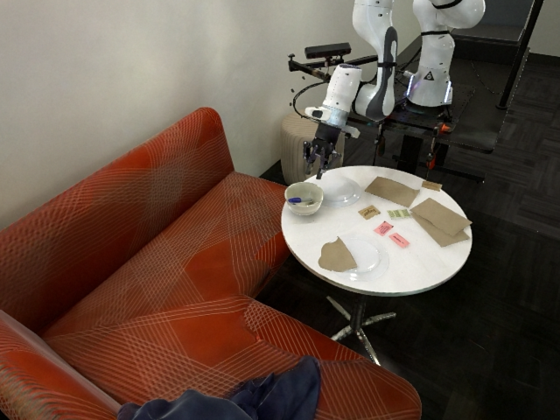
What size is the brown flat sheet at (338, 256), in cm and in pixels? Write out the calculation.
Actual span ≈ 9.9 cm
Edges: (320, 267), (349, 250)
Span in pixels = sqrt((349 - 320)^2 + (267 - 250)^2) = 34 px
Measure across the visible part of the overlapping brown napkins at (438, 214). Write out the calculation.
Actual span ≈ 15.8 cm
Edges: (420, 203), (462, 229)
Span in pixels = sqrt((462 - 420)^2 + (229 - 203)^2) = 49 px
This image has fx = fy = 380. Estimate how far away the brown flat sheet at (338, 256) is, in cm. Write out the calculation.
Depth = focal length * actual span / span in pixels = 380 * 9.9 / 34 = 110.6 cm
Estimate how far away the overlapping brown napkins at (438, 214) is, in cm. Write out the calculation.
Depth = focal length * actual span / span in pixels = 380 * 15.8 / 49 = 122.5 cm
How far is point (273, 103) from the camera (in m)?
2.391
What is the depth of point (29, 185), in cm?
131.9
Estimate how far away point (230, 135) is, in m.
2.144
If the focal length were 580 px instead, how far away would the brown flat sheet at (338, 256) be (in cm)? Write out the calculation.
Depth = focal length * actual span / span in pixels = 580 * 9.9 / 34 = 168.9 cm
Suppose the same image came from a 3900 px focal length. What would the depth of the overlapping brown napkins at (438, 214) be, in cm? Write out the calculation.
Depth = focal length * actual span / span in pixels = 3900 * 15.8 / 49 = 1257.6 cm
